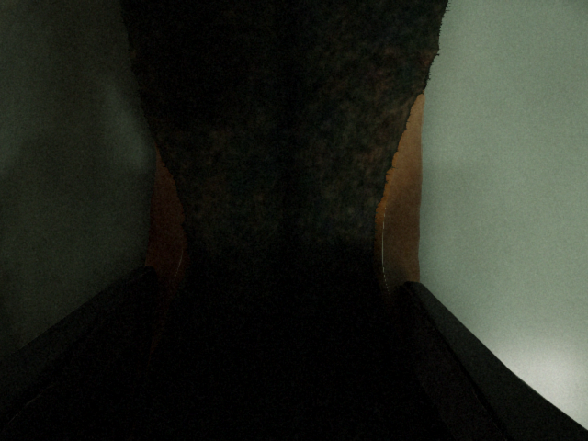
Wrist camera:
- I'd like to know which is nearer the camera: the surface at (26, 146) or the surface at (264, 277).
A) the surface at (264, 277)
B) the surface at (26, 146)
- A
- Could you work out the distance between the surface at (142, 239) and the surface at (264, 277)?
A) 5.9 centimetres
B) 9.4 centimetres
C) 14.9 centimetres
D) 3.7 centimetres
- D
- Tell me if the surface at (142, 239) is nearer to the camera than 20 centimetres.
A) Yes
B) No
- A
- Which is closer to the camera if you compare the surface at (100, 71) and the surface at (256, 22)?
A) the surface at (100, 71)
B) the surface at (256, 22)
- B
